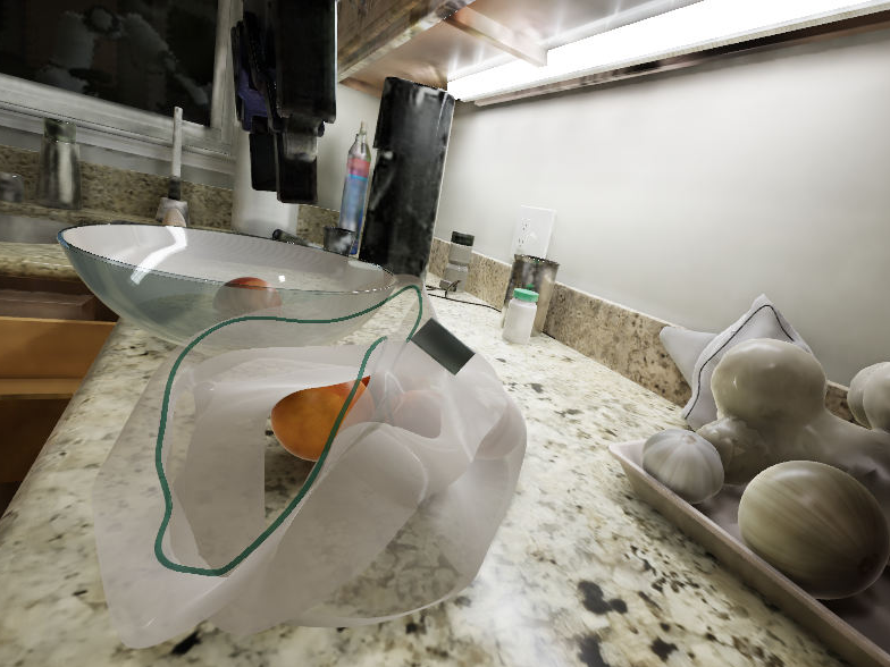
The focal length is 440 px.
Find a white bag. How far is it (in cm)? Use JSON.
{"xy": [401, 463], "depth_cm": 20.4}
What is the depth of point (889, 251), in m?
0.449
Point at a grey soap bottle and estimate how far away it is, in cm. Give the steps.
Position in the image: (53, 191)
Edge pixels: (57, 208), (66, 121)
Size in pixels = sqrt((66 - 57)^2 + (208 - 121)^2) = 87 px
Real size ≈ 19.1 cm
Depth = focal length * real size / size in pixels = 440 * 19.1 / 87 = 96.6 cm
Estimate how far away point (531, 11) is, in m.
0.653
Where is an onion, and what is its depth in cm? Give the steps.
Position in the image: (790, 529)
Edge pixels: (781, 573), (853, 478)
Size in pixels = sqrt((853 - 781)^2 + (573 - 478)^2) = 119 px
Real size ≈ 7.3 cm
Depth = focal length * real size / size in pixels = 440 * 7.3 / 119 = 27.0 cm
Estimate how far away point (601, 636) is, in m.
0.224
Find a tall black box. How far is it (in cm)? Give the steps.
Position in the image: (416, 137)
Edge pixels: (384, 79), (432, 295)
Size in pixels = sqrt((432 - 384)^2 + (295 - 79)^2) = 221 px
Real size ≈ 46.1 cm
Depth = focal length * real size / size in pixels = 440 * 46.1 / 221 = 91.8 cm
